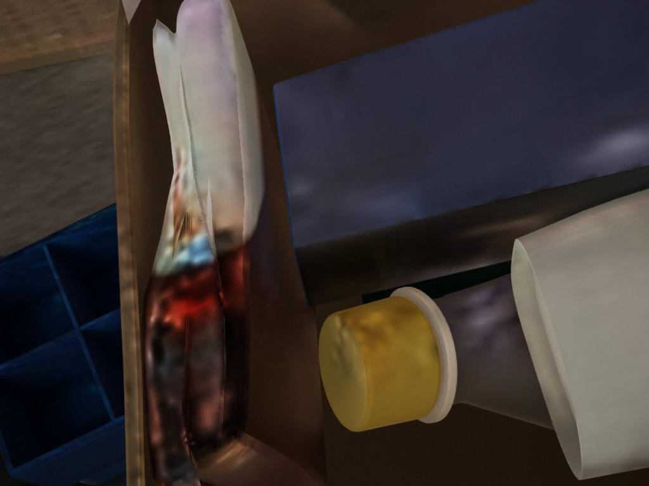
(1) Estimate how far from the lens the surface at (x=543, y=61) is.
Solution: Around 22.0 centimetres.
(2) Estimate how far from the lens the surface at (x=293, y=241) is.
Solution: Around 21.6 centimetres.
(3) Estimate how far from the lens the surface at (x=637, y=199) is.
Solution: Around 20.9 centimetres.
